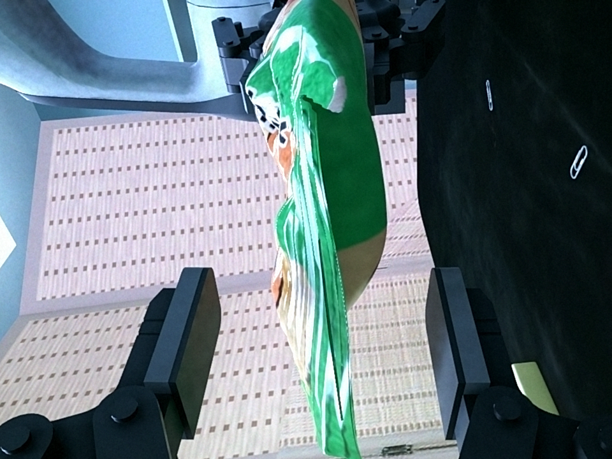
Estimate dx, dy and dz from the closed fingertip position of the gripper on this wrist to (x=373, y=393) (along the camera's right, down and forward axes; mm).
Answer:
(113, 266, 796)

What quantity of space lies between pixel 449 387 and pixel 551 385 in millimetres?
328

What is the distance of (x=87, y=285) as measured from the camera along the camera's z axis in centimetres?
135.5

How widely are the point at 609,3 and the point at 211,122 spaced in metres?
1.313

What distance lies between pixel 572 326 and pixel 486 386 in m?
0.273

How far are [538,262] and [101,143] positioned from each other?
1343 millimetres

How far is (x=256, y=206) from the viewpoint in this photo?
1.383 m

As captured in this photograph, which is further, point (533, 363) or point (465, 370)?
point (533, 363)

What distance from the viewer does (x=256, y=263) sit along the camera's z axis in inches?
52.14

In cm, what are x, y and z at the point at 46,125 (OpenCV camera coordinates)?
(-70.8, -28.5, 153.6)

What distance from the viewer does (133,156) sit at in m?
1.476

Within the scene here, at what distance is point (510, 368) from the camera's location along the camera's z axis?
0.382 feet

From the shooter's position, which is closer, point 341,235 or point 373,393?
point 341,235

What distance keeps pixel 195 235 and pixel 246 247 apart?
13.4cm

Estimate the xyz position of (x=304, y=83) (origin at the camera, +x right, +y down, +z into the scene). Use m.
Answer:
(0.000, -0.044, 0.165)

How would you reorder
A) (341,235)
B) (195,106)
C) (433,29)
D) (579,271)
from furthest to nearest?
(195,106) → (579,271) → (433,29) → (341,235)

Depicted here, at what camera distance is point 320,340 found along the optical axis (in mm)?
144

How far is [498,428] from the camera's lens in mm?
100

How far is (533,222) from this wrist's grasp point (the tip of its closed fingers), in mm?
301

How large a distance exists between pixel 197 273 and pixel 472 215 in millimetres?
503

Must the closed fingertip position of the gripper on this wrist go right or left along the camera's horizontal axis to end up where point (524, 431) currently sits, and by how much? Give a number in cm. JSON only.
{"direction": "right", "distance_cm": 3.6}

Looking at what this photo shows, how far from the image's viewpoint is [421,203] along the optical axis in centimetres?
98.0

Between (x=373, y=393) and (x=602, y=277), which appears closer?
(x=602, y=277)

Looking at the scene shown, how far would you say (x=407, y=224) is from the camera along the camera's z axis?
131.7 centimetres

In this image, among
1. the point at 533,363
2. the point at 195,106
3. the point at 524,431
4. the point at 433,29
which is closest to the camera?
the point at 524,431

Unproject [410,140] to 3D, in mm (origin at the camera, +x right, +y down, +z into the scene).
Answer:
(273, -233, 1411)

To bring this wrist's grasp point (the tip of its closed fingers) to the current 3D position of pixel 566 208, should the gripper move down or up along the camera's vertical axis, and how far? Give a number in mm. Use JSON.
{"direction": "up", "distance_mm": 32}
